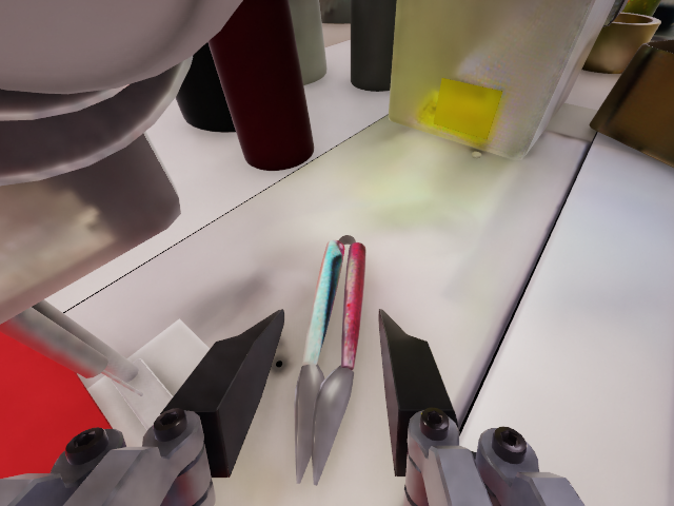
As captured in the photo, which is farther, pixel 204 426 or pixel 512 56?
pixel 512 56

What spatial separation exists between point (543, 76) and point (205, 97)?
237 mm

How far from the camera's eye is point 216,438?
0.069 meters

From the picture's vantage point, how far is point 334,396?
0.105 meters

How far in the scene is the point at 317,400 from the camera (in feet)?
0.345

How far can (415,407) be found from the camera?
6.4cm

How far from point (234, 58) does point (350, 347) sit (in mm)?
165

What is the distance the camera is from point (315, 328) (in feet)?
0.393

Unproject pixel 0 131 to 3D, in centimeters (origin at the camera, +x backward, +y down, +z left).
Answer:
(-2.6, -1.0, 2.7)

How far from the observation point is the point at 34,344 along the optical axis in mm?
71

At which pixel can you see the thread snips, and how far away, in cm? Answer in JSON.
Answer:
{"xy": [325, 404], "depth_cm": 10.3}

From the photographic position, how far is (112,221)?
0.057 m

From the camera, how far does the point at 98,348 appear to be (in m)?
0.099

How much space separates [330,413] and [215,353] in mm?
44

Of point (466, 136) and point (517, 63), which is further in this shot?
point (466, 136)

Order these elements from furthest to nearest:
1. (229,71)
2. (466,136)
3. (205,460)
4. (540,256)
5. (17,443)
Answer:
(466,136) > (229,71) > (540,256) > (17,443) > (205,460)

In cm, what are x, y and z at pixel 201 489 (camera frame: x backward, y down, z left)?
(-6.4, 4.9, 2.8)

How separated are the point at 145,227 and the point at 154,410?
0.077 meters
